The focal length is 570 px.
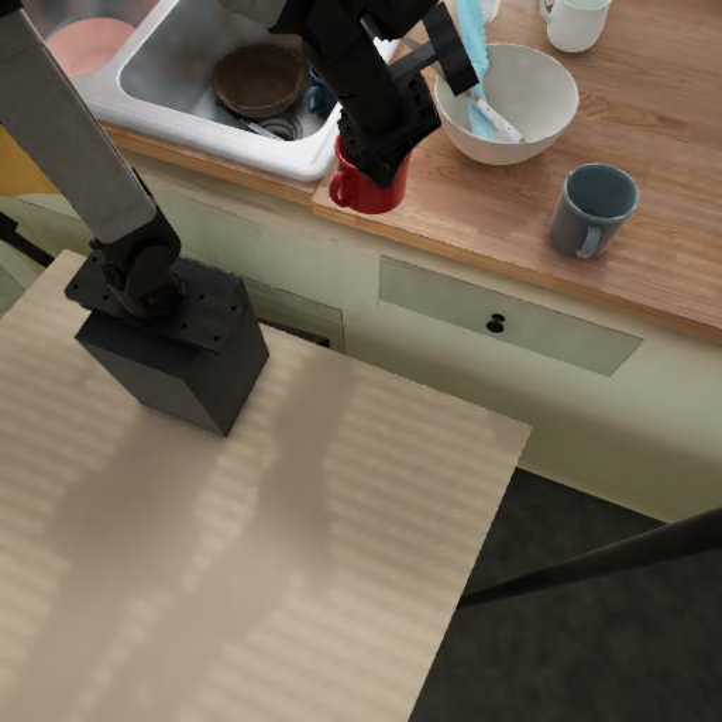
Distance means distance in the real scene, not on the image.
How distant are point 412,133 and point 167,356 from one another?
1.156 feet

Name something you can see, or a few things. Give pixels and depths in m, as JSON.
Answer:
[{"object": "white mug", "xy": [574, 23], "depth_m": 0.881}, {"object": "drawer", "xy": [601, 346], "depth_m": 0.868}, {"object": "knife", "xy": [497, 120], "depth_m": 0.812}, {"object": "grey mug", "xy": [595, 219], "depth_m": 0.683}, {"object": "wooden bowl", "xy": [279, 74], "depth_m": 1.177}]

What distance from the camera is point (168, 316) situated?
0.622 m

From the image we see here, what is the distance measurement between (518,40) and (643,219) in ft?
1.296

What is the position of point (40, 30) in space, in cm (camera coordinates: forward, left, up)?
(119.2, 66.9, 68.9)

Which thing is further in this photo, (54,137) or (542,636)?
(542,636)

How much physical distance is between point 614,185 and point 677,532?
19.60 inches

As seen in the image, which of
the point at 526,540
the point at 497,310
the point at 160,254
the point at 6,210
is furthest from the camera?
the point at 526,540

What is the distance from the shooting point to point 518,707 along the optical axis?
1.331m

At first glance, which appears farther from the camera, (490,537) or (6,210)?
(490,537)

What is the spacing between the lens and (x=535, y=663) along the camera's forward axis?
1369 millimetres

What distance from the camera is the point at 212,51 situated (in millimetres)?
1126

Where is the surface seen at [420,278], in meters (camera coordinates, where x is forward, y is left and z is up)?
(0.897, -0.094, 0.129)

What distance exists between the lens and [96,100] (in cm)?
89.1

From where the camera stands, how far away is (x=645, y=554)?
1.428ft

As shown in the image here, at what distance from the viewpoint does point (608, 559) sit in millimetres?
499

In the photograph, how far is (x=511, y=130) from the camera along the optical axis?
819 millimetres

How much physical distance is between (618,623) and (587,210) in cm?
109.9
